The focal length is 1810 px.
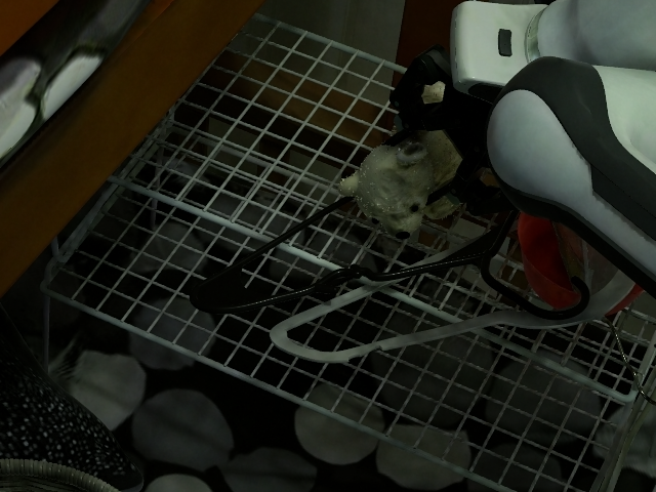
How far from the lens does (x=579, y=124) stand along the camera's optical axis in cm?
109.0

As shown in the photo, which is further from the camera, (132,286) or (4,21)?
(132,286)

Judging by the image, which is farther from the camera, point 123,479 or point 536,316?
point 123,479

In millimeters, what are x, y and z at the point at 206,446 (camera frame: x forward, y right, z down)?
(1756, -118, 195)

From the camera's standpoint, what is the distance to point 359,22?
288.4 centimetres

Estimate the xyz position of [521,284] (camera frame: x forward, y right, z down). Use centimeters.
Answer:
(196.1, 21.0, 4.2)

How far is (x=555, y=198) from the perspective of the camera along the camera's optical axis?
110.6 centimetres

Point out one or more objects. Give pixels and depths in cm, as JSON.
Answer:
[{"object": "wire shelf", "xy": [138, 189], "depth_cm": 151.4}, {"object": "black clothes hanger", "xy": [206, 294], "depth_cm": 143.1}, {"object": "white wire rack", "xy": [470, 475], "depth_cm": 157.9}, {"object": "white clothes hanger", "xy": [603, 304], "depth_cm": 139.5}]

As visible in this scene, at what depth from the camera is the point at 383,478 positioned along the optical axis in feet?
5.733

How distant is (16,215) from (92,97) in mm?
85

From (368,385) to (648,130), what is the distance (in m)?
0.737

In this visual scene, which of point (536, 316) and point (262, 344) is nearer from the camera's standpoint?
point (536, 316)

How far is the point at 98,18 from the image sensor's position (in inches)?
38.78

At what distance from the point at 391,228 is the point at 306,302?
431 mm

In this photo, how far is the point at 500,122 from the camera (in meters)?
1.128

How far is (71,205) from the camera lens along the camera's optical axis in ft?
3.493

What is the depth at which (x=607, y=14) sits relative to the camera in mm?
1178

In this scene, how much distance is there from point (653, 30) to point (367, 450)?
2.398ft
